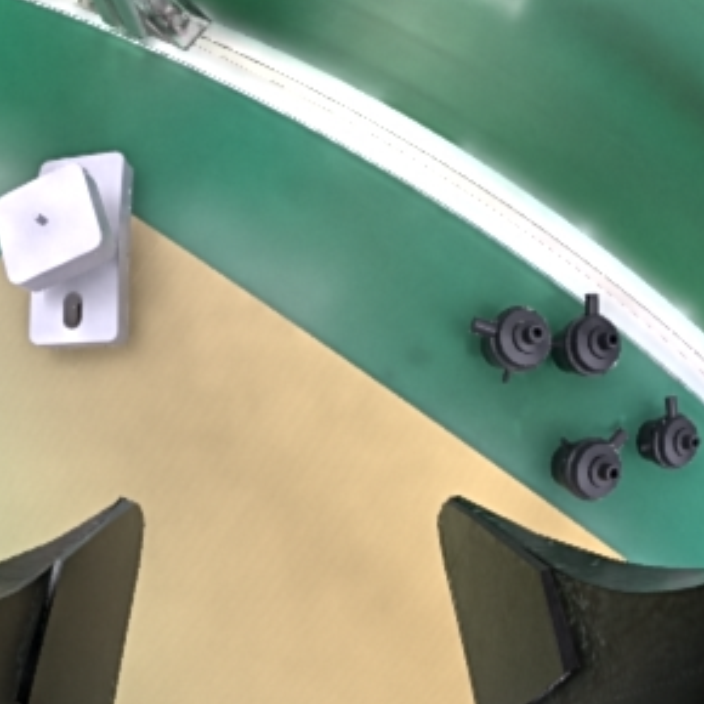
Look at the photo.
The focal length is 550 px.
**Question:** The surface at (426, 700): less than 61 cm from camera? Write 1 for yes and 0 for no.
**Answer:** 1

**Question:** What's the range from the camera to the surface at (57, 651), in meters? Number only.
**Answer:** 0.074

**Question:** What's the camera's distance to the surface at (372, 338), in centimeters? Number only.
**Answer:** 30.8

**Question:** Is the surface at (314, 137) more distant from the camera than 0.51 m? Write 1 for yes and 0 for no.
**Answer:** 0

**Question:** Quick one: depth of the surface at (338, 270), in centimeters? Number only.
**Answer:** 31.1

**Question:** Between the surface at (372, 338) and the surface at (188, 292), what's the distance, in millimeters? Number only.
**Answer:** 108

